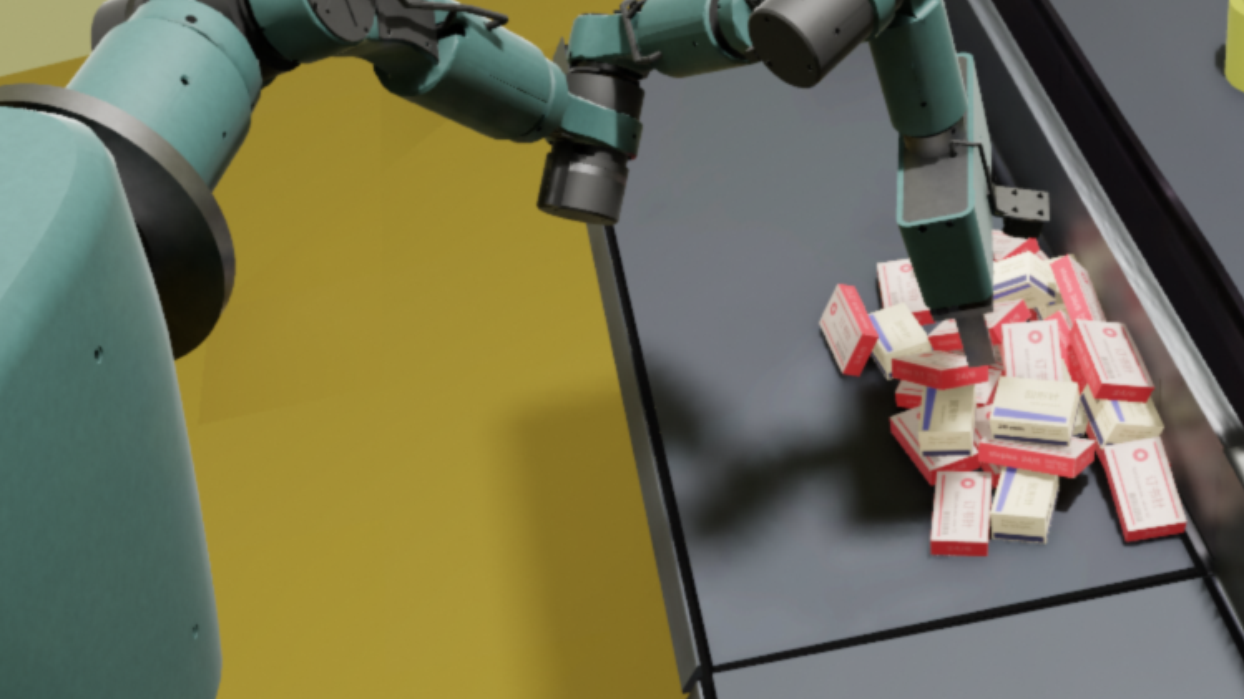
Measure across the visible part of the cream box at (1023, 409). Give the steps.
Actual size ~ 5.5 cm
Edge pixels: (992, 406), (1076, 415)
Apparent size = sqrt((1076 - 992)**2 + (415 - 406)**2) = 84 px
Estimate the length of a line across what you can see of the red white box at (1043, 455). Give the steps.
Actual size ~ 7.7 cm
Edge pixels: (978, 453), (1094, 458)
Apparent size = sqrt((1094 - 978)**2 + (458 - 453)**2) = 116 px
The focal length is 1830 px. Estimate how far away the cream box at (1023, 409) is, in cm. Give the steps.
Depth = focal length * actual size / apparent size = 1830 * 5.5 / 84 = 119.8 cm
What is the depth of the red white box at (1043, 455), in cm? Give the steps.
Depth = focal length * actual size / apparent size = 1830 * 7.7 / 116 = 121.5 cm
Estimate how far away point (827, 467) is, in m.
1.349
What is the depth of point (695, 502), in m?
1.356
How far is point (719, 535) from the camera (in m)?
1.326
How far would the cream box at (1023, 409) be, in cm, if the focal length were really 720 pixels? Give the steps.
Depth = focal length * actual size / apparent size = 720 * 5.5 / 84 = 47.1 cm
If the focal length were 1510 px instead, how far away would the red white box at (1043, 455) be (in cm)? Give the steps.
Depth = focal length * actual size / apparent size = 1510 * 7.7 / 116 = 100.2 cm
